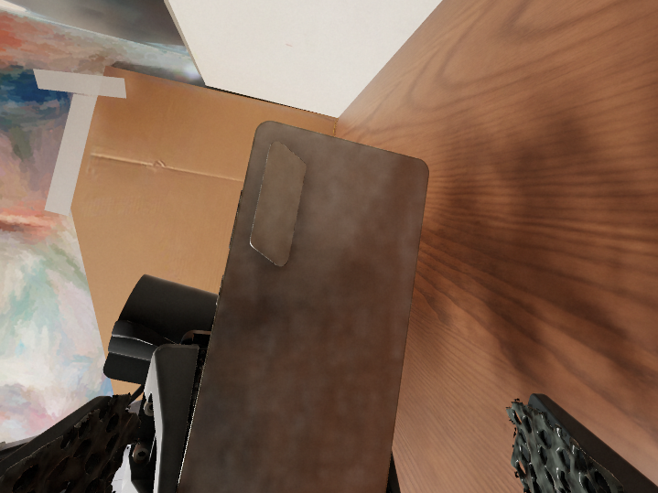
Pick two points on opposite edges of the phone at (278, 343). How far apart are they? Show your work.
Actual span ~ 7.3 cm
Opposite edges: (211, 333), (403, 362)
Span in pixels = sqrt((403 - 211)**2 + (362 - 333)**2) = 194 px
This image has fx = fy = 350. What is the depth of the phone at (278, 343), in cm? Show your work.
Depth = focal length * actual span / span in pixels = 350 * 7.3 / 194 = 13.2 cm
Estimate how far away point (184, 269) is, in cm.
89.9
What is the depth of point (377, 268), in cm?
14.0
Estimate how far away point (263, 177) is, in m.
0.128
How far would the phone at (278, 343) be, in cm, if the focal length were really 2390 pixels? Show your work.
Depth = focal length * actual span / span in pixels = 2390 * 7.3 / 194 = 89.9 cm
